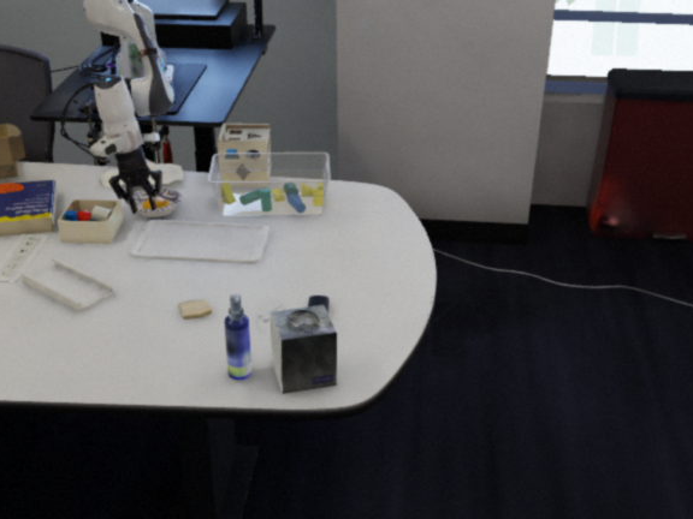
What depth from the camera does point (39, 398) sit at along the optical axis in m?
1.92

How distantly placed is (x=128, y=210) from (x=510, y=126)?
5.771ft

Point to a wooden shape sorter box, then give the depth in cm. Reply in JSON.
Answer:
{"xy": [243, 138], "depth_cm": 277.4}

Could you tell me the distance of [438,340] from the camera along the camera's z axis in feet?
11.26

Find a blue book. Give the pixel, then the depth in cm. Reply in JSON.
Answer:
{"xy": [9, 207], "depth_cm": 257.0}

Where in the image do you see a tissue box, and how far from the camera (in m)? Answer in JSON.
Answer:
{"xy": [308, 369], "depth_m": 1.923}

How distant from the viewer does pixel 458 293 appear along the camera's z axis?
371.3cm

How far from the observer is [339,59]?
12.269 ft

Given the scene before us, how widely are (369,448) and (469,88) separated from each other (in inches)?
61.40

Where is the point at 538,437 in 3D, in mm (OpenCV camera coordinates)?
(598, 556, 2969)

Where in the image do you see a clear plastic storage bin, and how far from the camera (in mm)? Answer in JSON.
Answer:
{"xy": [292, 195], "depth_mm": 2585}

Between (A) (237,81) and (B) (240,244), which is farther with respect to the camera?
(A) (237,81)

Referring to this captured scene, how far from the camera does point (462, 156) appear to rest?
12.771 feet

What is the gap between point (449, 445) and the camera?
2.94 metres

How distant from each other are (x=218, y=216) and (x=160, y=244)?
0.704ft

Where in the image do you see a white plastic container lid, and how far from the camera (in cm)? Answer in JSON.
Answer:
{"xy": [240, 236], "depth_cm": 251.6}

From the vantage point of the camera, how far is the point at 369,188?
2793mm

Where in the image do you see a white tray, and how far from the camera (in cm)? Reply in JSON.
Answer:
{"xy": [76, 297], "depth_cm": 224.0}

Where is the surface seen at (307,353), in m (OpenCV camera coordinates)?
(-0.078, 0.189, 1.904)

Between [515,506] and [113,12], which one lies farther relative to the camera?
[515,506]

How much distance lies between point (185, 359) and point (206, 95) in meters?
1.24

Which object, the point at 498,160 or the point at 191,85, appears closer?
the point at 191,85

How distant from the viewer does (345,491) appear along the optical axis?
108.46 inches
